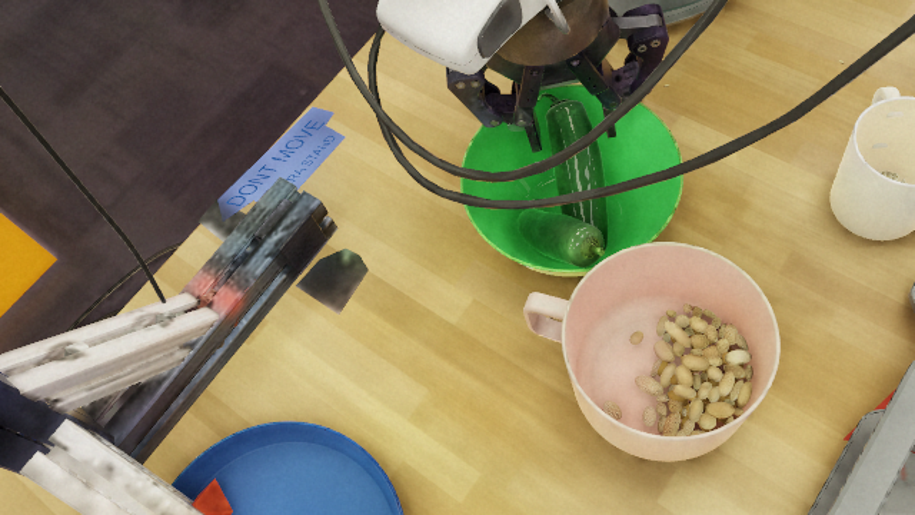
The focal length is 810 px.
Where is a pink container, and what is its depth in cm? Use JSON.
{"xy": [721, 286], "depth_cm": 52.6}
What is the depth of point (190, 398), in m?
0.605
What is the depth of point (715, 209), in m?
0.616
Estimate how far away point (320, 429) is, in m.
0.566
